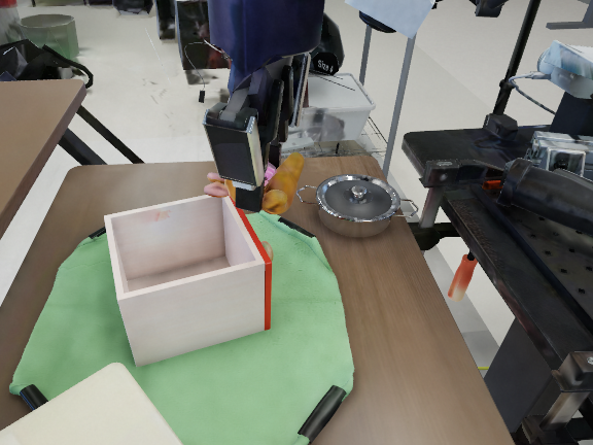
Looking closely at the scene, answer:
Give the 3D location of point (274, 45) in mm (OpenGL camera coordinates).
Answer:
(-14, 105, -275)

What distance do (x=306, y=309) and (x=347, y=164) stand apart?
289mm

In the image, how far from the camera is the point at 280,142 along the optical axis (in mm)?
386

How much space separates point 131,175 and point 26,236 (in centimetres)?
120.1

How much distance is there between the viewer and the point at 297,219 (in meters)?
0.577

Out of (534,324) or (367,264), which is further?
(367,264)

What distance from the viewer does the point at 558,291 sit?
0.448m

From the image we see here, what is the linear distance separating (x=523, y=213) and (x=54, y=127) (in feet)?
1.688

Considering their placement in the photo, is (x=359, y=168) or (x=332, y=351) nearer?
(x=332, y=351)

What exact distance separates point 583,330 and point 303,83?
1.034 ft

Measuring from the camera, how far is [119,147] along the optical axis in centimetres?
65.0

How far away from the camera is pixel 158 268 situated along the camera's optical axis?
48.0 cm

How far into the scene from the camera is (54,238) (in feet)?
1.737

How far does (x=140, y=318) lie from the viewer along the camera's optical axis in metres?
0.364

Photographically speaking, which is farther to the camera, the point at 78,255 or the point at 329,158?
the point at 329,158

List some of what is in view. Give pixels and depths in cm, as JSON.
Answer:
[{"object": "pot", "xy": [325, 215], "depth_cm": 55.7}, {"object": "orange plush toy", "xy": [278, 195], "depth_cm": 34.7}]

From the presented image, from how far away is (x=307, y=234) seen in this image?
538 mm

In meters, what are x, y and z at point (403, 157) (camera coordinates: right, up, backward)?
(0.478, 0.296, -2.145)
